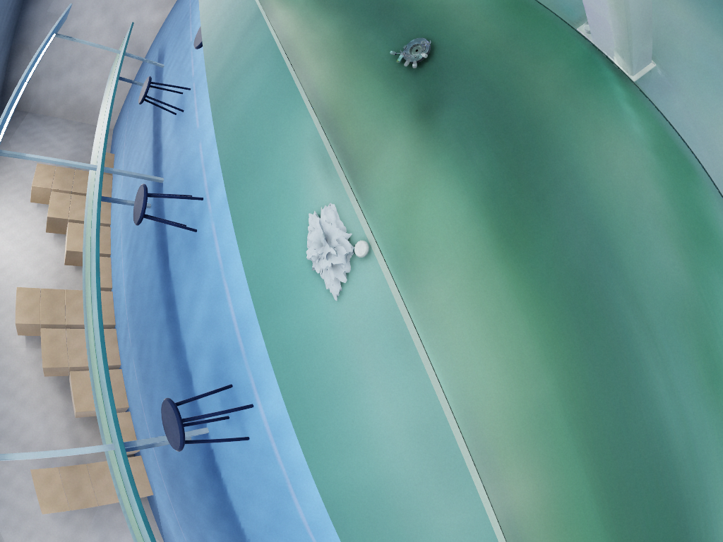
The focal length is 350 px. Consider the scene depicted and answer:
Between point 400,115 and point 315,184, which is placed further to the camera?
point 315,184

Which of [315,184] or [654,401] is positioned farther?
[315,184]

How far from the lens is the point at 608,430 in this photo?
0.252m

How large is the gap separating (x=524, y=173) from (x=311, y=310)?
1.113 ft

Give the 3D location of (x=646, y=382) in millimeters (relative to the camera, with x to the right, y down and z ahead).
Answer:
(260, 102, 235)

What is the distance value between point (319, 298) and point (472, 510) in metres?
0.348

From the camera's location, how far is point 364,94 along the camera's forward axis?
0.468 m

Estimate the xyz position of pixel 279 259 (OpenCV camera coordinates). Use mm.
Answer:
(-132, -19, 558)

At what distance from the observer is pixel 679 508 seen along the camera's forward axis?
183 mm

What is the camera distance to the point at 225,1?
901 mm

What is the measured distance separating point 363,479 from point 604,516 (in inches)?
12.37

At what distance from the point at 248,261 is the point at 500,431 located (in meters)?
0.498

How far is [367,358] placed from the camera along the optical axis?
43.6 centimetres

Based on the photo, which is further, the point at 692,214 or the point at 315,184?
the point at 315,184

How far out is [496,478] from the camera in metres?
0.317

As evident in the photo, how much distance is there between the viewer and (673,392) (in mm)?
215

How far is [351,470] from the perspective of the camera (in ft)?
1.446
